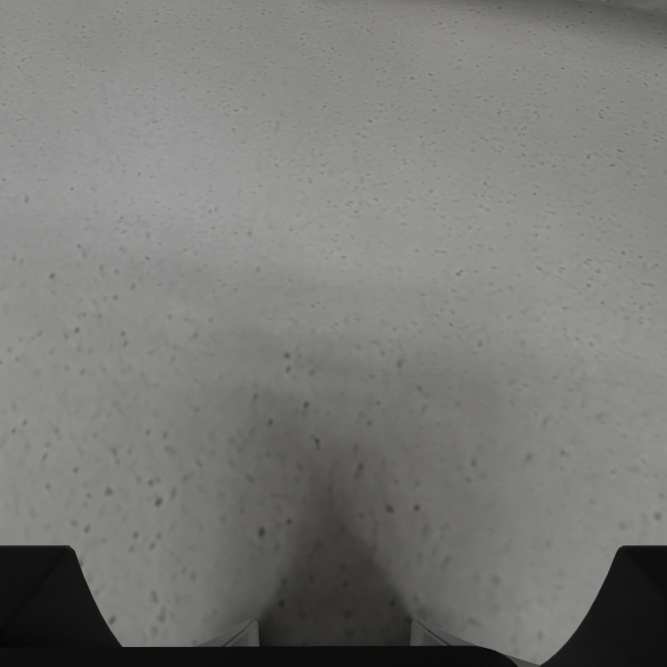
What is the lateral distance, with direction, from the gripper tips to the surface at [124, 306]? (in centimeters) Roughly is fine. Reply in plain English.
The left/right displacement of the surface at [124, 306] relative to the tool tip is 8cm to the left.
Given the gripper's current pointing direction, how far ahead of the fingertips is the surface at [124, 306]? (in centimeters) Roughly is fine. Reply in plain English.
The remaining forward travel before the fingers are even with the surface at [124, 306] is 8cm.
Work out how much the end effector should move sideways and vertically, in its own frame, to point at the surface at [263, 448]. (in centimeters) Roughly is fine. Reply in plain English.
To line the gripper up with the surface at [263, 448] in its own frame, it should move 2cm to the left and 4cm up.
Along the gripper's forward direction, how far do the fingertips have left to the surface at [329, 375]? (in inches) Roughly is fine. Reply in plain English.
Along the tool axis, the surface at [329, 375] sits beyond the tool tip by 2in.
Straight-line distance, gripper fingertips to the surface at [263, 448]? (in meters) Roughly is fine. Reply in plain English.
Straight-line range from the fingertips to the surface at [263, 448]: 0.06m.
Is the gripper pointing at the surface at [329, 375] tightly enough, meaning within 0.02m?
nope
